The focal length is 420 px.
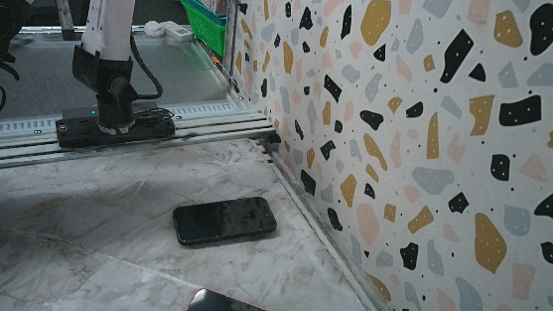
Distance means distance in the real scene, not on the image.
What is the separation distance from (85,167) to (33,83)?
0.323 m

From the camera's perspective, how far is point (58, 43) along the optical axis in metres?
1.057

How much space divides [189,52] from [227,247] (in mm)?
696

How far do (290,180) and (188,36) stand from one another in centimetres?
58.3

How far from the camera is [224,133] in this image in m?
0.836

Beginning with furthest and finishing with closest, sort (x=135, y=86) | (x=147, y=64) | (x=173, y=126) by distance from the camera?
(x=147, y=64) > (x=135, y=86) > (x=173, y=126)

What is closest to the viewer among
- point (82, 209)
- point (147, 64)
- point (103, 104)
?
point (82, 209)

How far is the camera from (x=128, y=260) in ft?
1.814

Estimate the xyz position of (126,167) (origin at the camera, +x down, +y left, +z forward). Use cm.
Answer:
(2.1, 25.7, 70.8)

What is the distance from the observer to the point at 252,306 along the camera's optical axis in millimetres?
513

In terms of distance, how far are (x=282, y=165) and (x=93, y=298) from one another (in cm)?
45.5

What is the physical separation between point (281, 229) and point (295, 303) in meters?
0.134

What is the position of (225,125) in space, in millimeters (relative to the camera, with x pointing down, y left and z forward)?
(-61, 105, 860)

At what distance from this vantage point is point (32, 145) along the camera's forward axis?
28.61 inches

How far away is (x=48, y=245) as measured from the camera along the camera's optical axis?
0.553 meters

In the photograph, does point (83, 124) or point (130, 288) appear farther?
point (83, 124)

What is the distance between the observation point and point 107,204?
63.1cm

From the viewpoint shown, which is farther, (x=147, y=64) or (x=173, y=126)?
(x=147, y=64)

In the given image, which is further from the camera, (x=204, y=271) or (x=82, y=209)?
(x=82, y=209)

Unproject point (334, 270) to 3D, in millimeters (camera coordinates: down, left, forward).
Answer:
(166, -82, 594)

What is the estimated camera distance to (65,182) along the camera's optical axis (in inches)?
25.85

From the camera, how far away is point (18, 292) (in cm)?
49.2

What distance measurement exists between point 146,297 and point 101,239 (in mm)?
118
